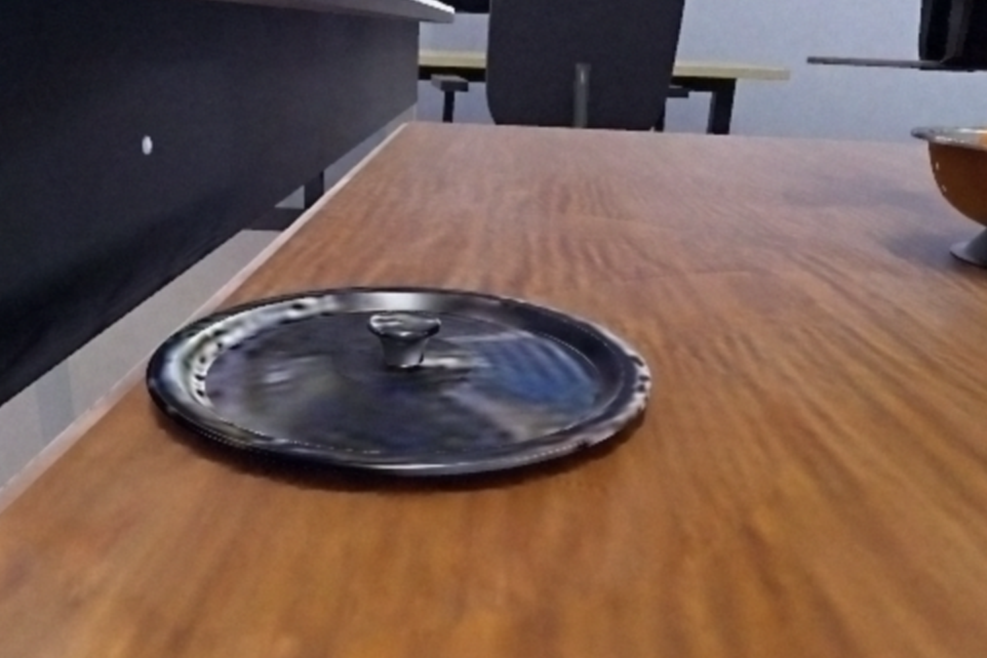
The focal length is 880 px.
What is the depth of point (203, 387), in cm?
16.7
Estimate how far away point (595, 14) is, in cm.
204.8
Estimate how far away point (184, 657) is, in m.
0.098
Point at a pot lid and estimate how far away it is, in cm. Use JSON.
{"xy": [484, 385], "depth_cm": 16.8}
